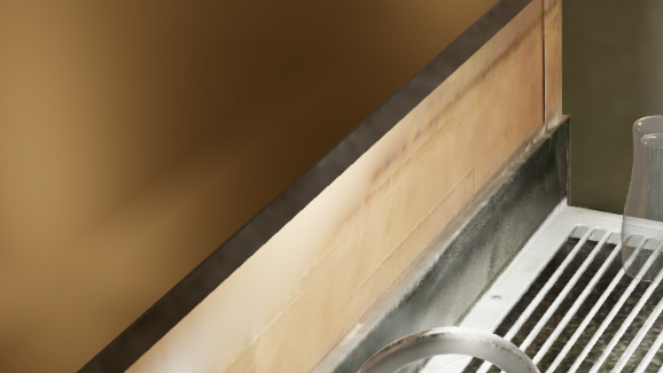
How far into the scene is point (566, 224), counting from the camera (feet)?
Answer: 6.3 feet
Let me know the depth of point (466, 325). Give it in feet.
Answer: 5.8 feet
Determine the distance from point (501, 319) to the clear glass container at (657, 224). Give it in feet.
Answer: 0.5 feet
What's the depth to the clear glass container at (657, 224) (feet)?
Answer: 5.9 feet
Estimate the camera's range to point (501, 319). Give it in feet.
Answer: 5.8 feet
